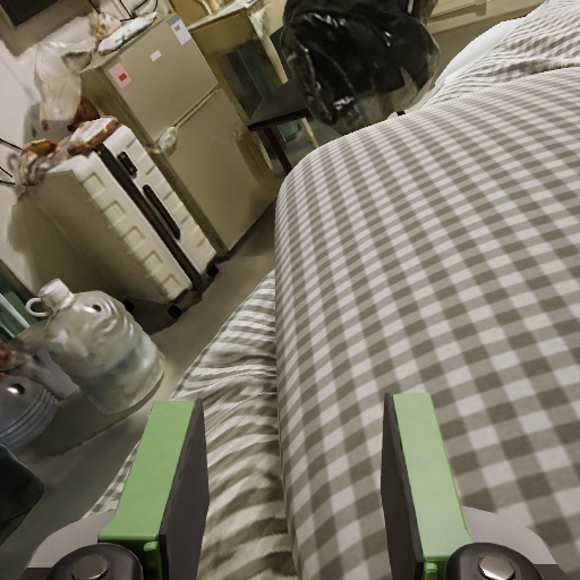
> I need to know which of pixel (209, 338) and pixel (572, 474) is farther from the camera.
Pixel (209, 338)
> which of pixel (424, 176) and pixel (295, 60) does the camera see from farther away
Pixel (295, 60)
> Estimate how far from the lens pixel (572, 403) is. Give it in metres.
~0.249m
> How far is pixel (572, 474) from pixel (209, 338)? Give it in metres.
~1.883m
> How far away from the viewer does pixel (258, 509) sit? Give it in metres.
~0.419m
> What distance is pixel (393, 424) from the camera at? Give it in metres.
~0.106m
> Kindly provide the distance between pixel (258, 509) and pixel (393, 424). Give it in metres.
~0.340m
> Pixel (295, 60) to pixel (572, 403), how far? Give it in metres.
~1.629m
